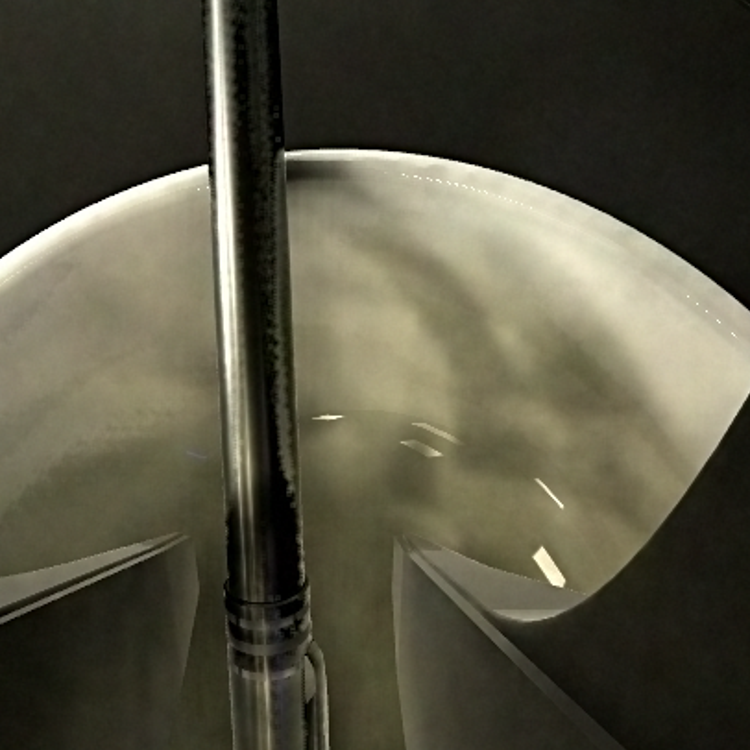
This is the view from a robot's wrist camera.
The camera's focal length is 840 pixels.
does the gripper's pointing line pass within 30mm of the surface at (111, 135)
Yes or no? No
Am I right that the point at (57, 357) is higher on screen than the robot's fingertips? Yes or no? Yes
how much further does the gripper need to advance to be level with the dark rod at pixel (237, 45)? 10mm
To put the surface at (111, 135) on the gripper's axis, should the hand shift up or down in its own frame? Up
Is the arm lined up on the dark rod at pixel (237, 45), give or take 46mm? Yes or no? No
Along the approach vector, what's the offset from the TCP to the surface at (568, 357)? 14mm
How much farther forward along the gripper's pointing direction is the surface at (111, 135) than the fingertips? 94mm
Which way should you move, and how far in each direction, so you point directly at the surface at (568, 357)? 39mm right; 25mm up
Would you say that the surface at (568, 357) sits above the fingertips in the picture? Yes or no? Yes
